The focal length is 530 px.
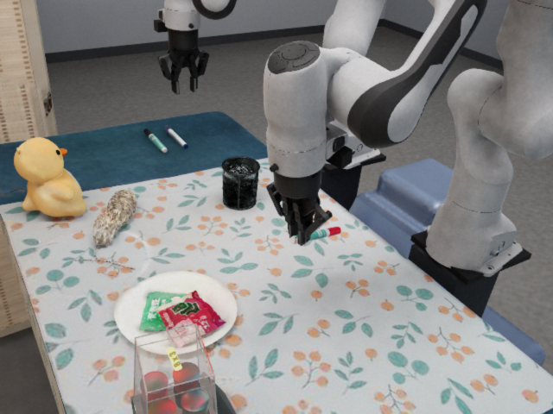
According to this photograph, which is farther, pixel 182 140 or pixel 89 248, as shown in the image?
pixel 182 140

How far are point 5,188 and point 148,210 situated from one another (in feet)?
1.171

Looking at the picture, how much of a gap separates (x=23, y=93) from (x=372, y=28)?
961 millimetres

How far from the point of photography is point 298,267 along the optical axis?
1.089 metres

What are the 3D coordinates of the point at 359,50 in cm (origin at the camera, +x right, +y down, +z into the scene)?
(19.6, -36.8, 123.3)

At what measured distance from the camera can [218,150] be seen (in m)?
1.504

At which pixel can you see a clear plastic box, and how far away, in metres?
(161, 372), 0.618 metres

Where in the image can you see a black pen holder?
(247,198)

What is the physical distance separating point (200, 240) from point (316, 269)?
262mm

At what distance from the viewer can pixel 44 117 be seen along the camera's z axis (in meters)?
1.521

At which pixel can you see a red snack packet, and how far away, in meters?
[186,311], 0.930 meters

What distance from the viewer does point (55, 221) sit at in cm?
116.4

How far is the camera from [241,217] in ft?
4.027

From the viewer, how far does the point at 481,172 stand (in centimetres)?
100.9

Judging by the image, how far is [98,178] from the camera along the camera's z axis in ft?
4.355

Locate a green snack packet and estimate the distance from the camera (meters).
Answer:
(149, 322), 0.924 meters

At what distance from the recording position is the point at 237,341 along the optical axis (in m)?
0.911

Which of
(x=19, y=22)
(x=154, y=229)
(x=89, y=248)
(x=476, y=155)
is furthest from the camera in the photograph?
(x=19, y=22)

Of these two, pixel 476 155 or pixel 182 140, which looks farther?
pixel 182 140

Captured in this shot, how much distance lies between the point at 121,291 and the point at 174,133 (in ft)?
2.184

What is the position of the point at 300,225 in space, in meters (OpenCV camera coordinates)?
(0.039, 0.031, 0.872)

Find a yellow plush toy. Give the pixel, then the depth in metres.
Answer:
(51, 192), 1.119 metres
